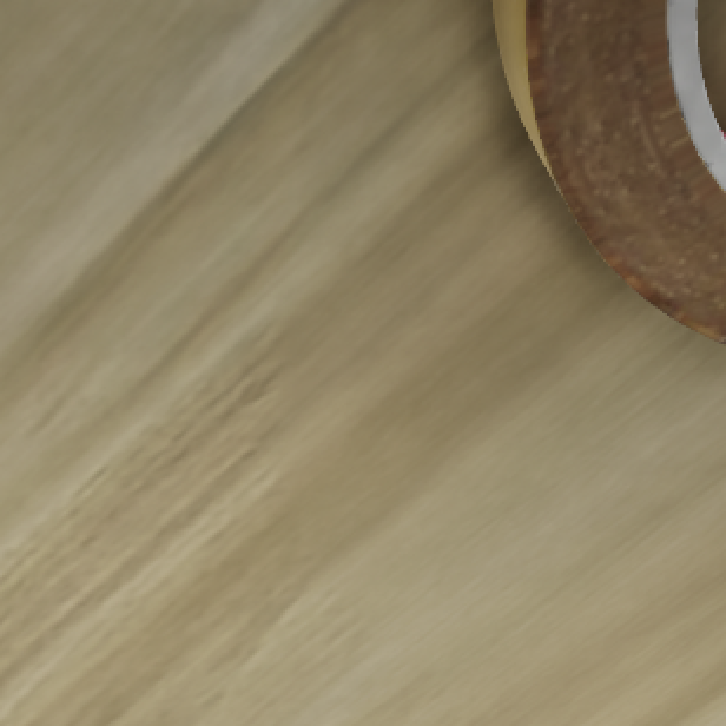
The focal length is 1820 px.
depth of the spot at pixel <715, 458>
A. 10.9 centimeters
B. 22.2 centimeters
B.
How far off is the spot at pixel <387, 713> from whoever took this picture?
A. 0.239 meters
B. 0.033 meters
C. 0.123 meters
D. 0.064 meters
A.
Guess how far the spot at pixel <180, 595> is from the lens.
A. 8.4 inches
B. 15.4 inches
A.
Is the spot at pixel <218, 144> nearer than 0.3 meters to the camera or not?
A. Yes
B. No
A.
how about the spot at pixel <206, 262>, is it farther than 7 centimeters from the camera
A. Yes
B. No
A.
